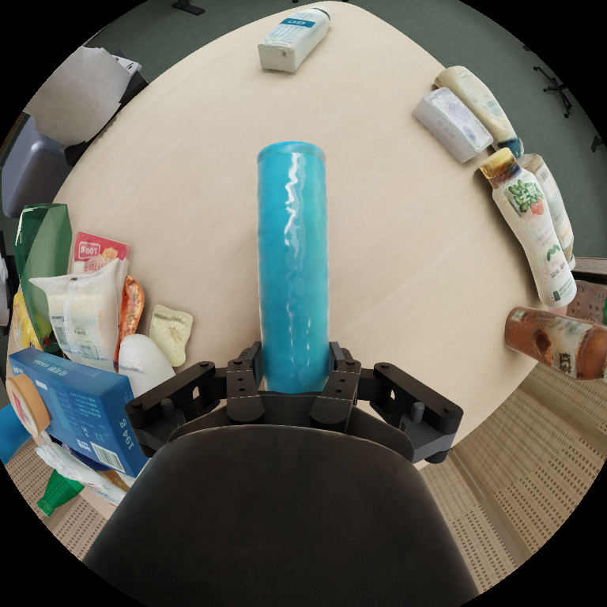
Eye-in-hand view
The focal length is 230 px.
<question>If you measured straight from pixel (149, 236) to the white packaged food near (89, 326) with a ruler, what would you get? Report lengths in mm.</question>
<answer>119 millimeters</answer>
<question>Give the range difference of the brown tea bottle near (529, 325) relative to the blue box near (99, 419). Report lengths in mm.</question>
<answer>54 millimeters</answer>
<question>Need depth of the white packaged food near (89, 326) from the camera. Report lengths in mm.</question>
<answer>176 millimeters</answer>
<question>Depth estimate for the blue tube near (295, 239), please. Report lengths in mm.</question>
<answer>124 millimeters</answer>
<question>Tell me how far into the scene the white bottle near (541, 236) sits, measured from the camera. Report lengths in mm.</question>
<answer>156 millimeters</answer>
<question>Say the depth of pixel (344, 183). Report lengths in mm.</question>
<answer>206 millimeters</answer>
